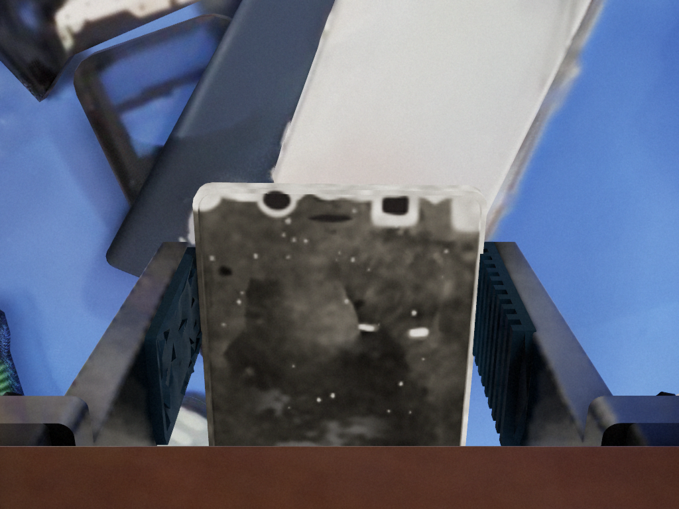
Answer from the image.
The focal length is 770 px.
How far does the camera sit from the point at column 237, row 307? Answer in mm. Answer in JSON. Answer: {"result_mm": 167}
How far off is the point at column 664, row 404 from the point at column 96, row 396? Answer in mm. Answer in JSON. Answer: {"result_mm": 78}
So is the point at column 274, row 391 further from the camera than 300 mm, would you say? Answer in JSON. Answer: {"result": false}
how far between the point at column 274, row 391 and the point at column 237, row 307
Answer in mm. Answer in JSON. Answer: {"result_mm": 23}
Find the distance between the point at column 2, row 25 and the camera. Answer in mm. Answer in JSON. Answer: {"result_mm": 205}
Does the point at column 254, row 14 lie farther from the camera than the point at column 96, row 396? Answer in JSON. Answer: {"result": true}
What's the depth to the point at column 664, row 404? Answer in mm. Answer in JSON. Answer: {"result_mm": 99}
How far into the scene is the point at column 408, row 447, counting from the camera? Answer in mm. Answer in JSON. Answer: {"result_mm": 86}
